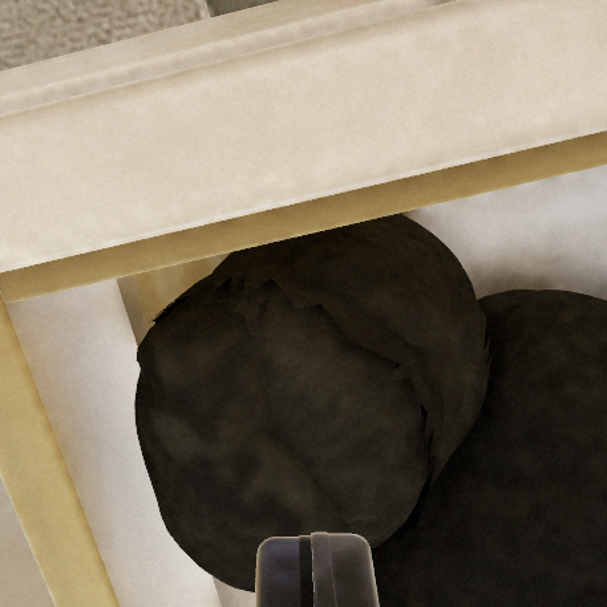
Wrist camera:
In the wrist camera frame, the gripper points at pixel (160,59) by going up.
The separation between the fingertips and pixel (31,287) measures 8.0 centimetres.
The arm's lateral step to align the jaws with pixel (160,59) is 2.3 centimetres left.
